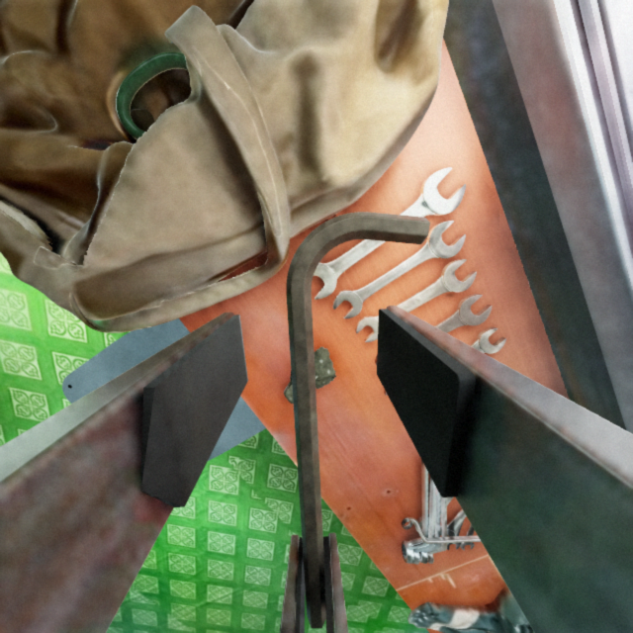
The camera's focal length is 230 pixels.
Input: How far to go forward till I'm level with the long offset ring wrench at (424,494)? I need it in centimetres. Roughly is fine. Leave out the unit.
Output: 15
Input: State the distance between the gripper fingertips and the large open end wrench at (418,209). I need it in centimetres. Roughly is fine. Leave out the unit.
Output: 20
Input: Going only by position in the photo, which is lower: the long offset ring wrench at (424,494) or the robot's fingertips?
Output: The long offset ring wrench at (424,494).
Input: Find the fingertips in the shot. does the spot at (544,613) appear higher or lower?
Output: Lower.
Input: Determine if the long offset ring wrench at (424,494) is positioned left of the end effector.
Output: Nope.
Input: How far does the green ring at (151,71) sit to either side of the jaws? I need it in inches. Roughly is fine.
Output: 5 left
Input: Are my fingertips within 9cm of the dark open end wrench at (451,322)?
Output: Nope.
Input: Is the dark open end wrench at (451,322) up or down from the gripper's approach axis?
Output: down
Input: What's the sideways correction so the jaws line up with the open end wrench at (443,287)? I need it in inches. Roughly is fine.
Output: 5 right
